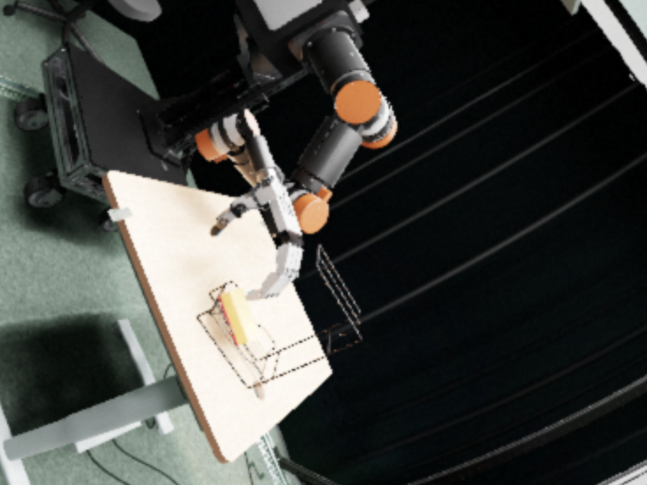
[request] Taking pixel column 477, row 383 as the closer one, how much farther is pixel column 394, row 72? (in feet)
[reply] 1.3
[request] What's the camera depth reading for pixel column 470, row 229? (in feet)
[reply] 8.3
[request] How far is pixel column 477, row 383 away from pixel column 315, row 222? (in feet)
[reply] 4.9
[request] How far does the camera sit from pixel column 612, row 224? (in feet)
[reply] 7.3
